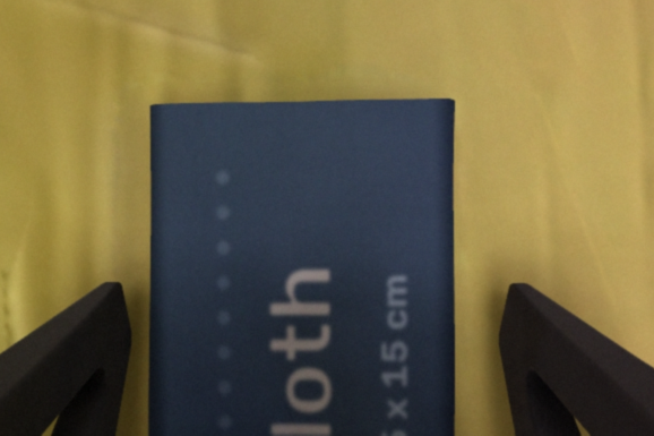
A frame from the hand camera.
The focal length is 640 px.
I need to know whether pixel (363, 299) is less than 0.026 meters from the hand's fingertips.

Yes

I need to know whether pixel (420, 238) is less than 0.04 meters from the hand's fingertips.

Yes

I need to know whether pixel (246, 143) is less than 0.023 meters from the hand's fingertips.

No

